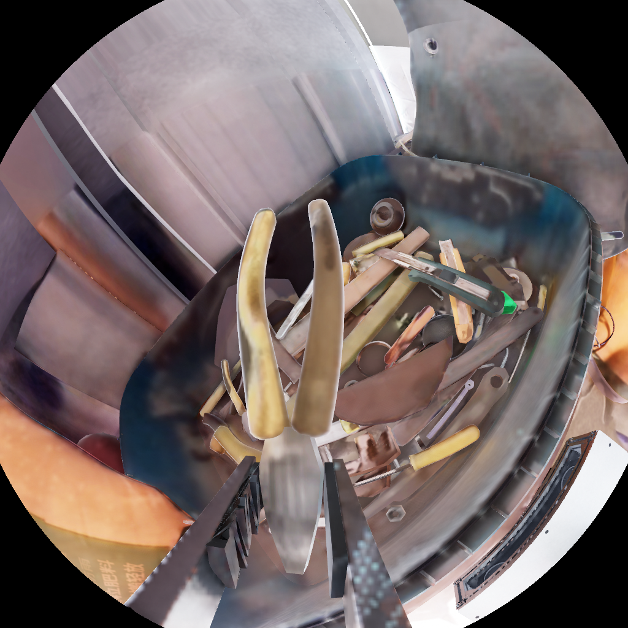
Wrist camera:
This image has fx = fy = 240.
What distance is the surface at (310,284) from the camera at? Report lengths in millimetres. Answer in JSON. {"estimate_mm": 374}
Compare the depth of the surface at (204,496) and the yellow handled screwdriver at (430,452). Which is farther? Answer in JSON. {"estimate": "surface at (204,496)"}
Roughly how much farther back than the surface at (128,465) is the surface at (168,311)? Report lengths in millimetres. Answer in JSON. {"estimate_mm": 135}
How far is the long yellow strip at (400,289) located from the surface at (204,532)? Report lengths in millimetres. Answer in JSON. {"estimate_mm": 321}
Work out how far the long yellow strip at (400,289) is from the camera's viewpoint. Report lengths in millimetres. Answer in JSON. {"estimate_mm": 309}
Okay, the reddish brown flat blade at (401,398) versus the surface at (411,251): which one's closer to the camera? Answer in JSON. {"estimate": "reddish brown flat blade at (401,398)"}
